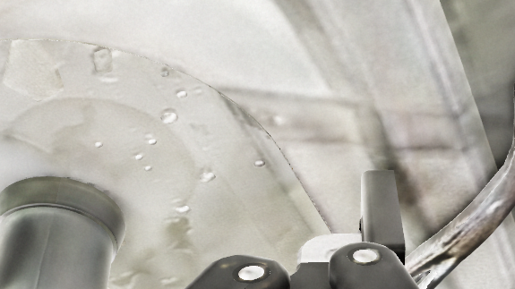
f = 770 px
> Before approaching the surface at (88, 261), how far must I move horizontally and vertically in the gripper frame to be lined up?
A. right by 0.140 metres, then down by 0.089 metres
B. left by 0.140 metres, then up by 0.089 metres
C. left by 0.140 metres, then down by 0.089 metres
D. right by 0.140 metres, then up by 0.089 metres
C. left by 0.140 metres, then down by 0.089 metres
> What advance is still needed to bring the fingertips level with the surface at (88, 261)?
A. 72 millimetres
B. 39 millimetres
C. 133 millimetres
C. 133 millimetres
